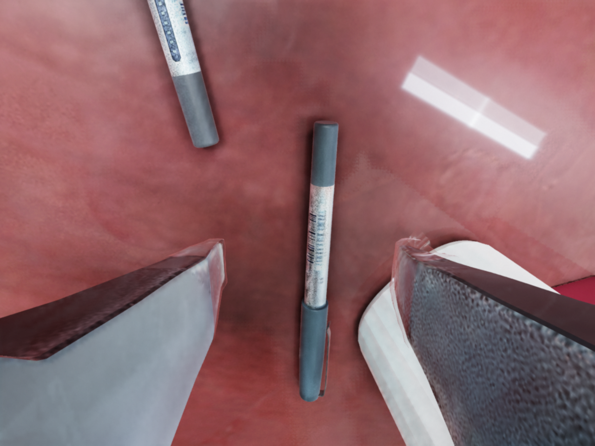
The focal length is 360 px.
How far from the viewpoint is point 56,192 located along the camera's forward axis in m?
0.122

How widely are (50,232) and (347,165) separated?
110 millimetres

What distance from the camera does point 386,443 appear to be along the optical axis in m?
0.231

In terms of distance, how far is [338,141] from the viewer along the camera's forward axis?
136mm

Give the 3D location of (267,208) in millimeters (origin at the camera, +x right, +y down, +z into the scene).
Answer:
(-12, -6, 142)

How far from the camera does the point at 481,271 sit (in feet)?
0.208

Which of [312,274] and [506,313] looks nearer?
[506,313]

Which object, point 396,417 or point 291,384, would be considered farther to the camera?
point 291,384

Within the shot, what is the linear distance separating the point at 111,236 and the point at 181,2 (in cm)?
8.2

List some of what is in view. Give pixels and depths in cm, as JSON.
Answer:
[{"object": "pen", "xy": [327, 141], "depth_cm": 12.5}]

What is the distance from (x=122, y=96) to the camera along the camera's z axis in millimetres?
114

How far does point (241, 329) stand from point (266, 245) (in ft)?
0.147

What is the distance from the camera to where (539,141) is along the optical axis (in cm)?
15.6

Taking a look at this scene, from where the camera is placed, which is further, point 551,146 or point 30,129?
point 551,146

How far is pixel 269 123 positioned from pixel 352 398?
15.9 centimetres

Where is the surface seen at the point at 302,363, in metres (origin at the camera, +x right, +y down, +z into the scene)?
(0.003, 0.066, 0.170)

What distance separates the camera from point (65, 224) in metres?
0.128

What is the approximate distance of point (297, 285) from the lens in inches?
6.36
